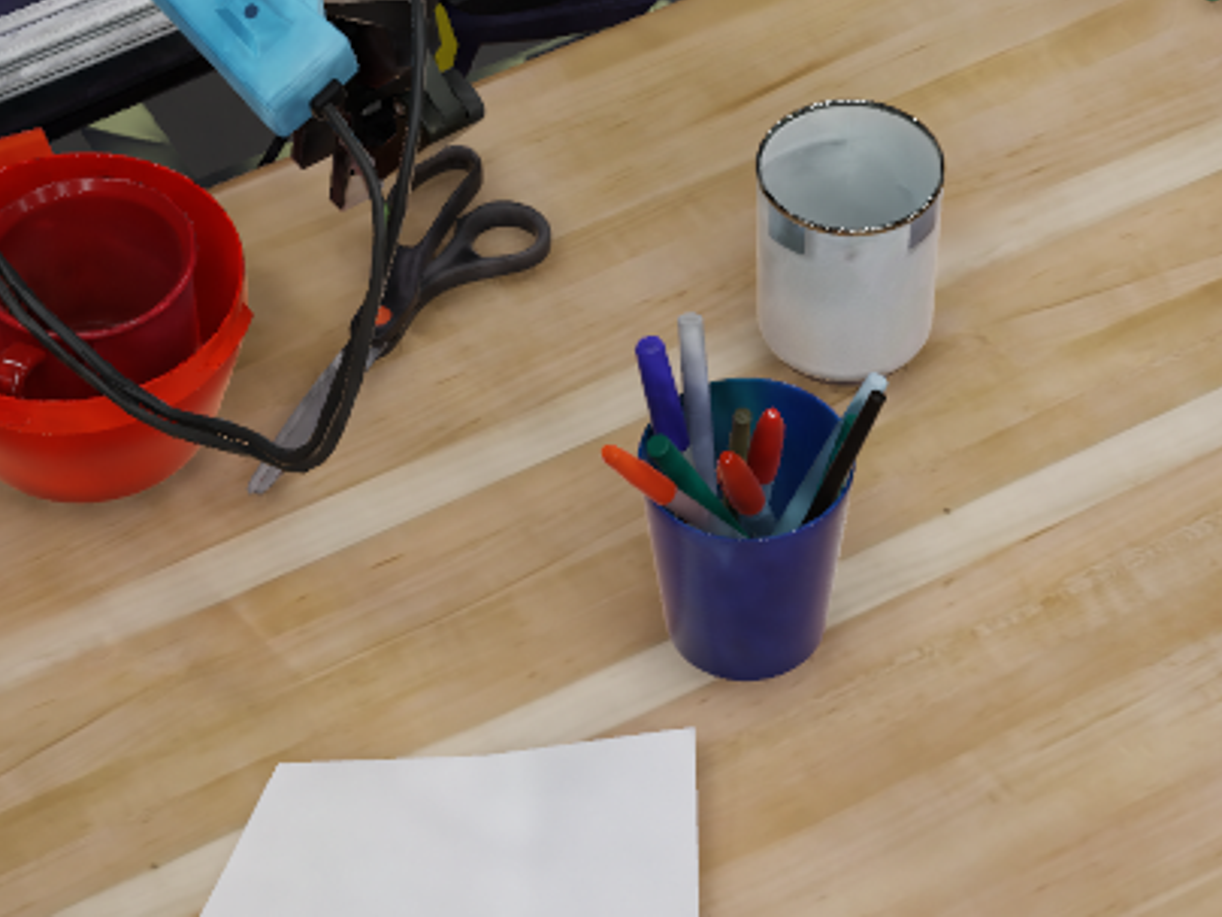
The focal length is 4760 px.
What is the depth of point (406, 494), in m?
1.89
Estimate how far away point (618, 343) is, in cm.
194.4
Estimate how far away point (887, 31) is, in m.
2.07
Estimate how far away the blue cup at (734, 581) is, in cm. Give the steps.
Actual size ≈ 6.9 cm
Opposite edges: (659, 593), (837, 567)
Size in the image = √((837 − 659)² + (593 − 567)²) = 180 px
Distance = focal length × actual size / size in the image = 4760 × 6.9 / 180 = 182.5 cm
